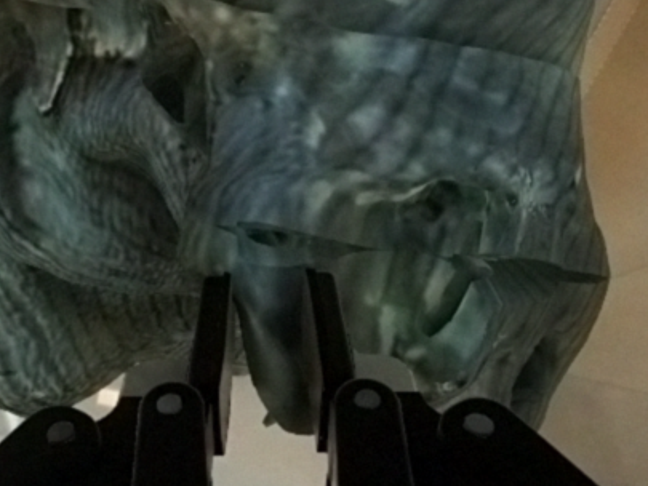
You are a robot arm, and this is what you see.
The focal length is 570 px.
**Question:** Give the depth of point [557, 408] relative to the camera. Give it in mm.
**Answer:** 478 mm

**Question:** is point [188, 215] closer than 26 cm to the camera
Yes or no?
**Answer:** yes

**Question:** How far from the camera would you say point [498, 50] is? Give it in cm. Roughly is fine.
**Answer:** 18 cm

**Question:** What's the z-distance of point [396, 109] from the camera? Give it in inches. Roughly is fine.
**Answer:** 6 in

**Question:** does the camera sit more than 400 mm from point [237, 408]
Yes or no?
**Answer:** no

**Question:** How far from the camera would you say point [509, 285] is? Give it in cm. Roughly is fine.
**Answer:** 17 cm

